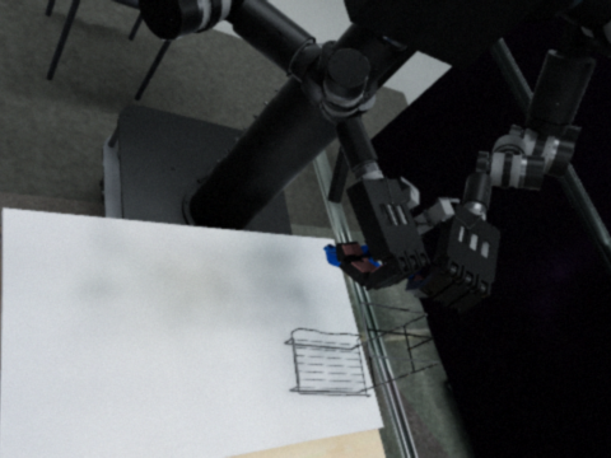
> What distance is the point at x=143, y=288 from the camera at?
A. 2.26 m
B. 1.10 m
B
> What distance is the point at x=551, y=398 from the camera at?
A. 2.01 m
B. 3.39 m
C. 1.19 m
A
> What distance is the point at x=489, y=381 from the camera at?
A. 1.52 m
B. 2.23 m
B
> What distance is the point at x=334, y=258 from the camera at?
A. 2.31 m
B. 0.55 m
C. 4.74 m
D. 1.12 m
D
